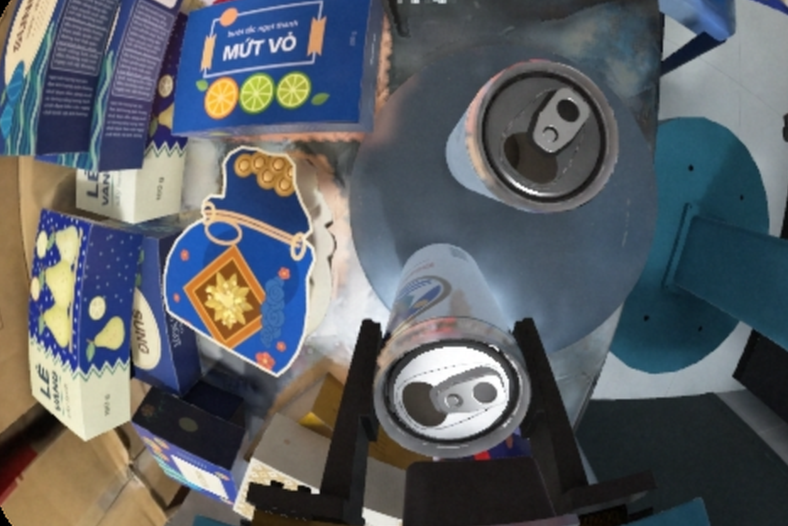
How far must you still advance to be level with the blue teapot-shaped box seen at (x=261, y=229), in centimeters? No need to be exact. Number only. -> 8
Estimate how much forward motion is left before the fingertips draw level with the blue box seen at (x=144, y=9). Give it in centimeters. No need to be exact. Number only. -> 9
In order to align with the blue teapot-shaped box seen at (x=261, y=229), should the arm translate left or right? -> left
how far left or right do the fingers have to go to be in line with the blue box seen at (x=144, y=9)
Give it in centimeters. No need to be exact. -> 18 left
